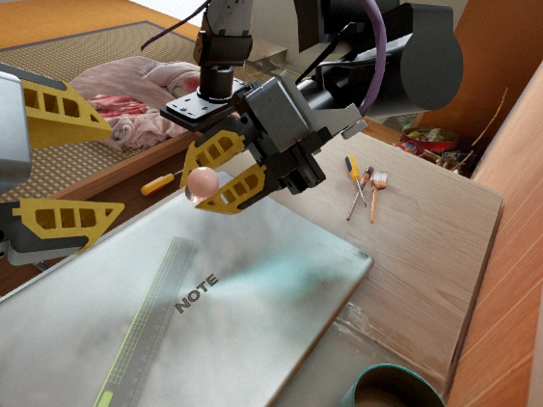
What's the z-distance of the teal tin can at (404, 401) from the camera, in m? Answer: 0.347 m.
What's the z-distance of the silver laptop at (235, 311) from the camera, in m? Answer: 0.367 m.
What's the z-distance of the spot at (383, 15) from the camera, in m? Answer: 0.287 m.
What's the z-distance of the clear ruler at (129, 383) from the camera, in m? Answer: 0.295 m.
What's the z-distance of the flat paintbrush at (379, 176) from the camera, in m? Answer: 0.635 m.
